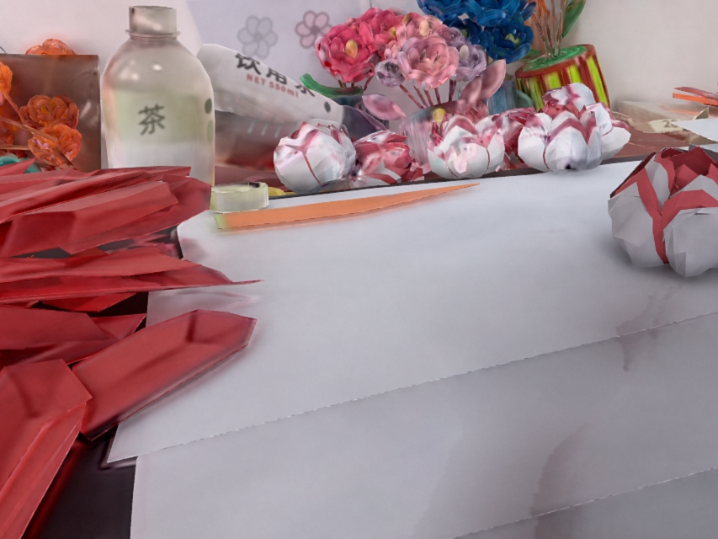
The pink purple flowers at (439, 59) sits 46.6 cm from the camera.
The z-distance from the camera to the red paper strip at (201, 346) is 20.6 cm.
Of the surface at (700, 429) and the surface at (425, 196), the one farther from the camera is the surface at (425, 196).
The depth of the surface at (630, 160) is 44.2 cm.
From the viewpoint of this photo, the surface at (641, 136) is 58.6 cm away.
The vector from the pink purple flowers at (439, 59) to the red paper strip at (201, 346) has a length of 33.1 cm.
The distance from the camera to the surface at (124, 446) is 17.2 cm.
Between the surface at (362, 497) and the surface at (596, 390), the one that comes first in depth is the surface at (362, 497).
